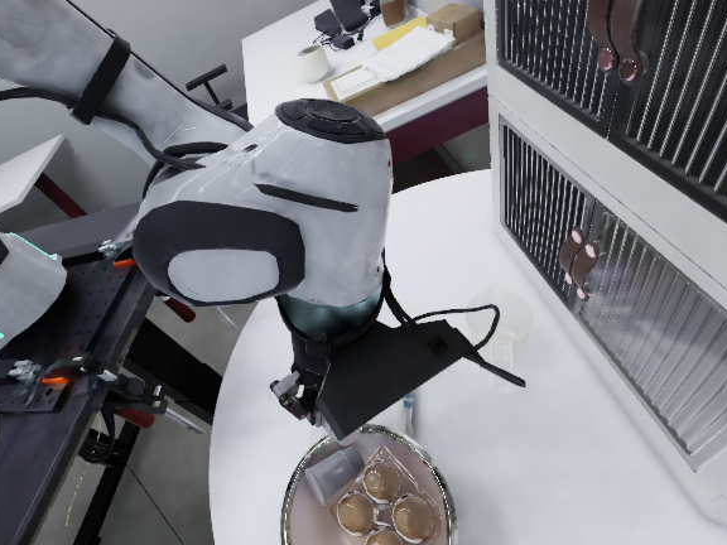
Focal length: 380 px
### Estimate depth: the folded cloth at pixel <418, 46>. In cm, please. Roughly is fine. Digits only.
109

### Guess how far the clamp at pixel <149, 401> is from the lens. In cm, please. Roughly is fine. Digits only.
51

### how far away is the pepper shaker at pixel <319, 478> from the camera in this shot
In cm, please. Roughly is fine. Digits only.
45

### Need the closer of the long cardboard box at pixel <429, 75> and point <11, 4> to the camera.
point <11, 4>

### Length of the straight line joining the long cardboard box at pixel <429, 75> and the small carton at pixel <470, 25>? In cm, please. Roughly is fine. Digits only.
15

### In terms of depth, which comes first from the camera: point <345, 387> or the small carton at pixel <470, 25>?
point <345, 387>

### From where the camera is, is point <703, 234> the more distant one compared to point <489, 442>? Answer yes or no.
No

